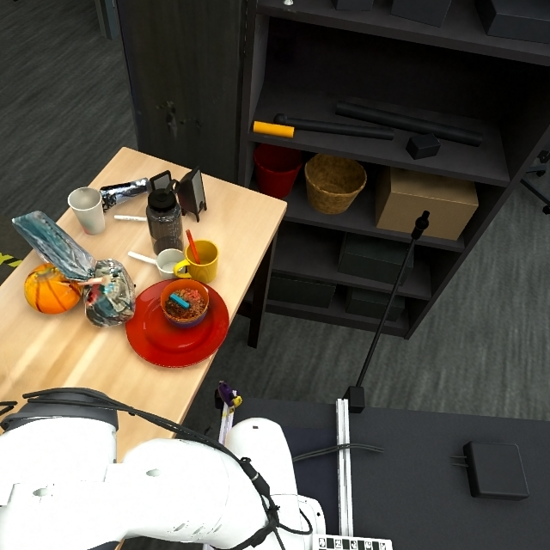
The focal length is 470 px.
1. In terms of distance from the camera, does the white cup located at (82, 198) exceed the orange toy basketball located at (58, 289)?
Yes.
2. If I drew a straight line from the yellow mug located at (207, 247) to the spot at (463, 465), how long would it be? Use m.
Approx. 0.84 m.
3. how far is the plastic bag located at (111, 289) from the spot at (206, 220) in real life
Use m.
Approx. 0.41 m.
4. Compute the depth of the spot at (206, 220) in camera coordinates. Use m.
Approx. 1.46 m.
5. I'd like to know which is nearer the camera: the spot at (166, 118) or the orange bowl located at (201, 290).
The orange bowl located at (201, 290).
6. Range to the spot at (234, 6)? Use m.
Approx. 1.23 m.
7. Guess how far the yellow mug located at (207, 247) is from the lens. Use m.
Approx. 1.31 m.
8. For this image, determine the depth of the plastic bag located at (111, 289). Use m.
Approx. 1.16 m.
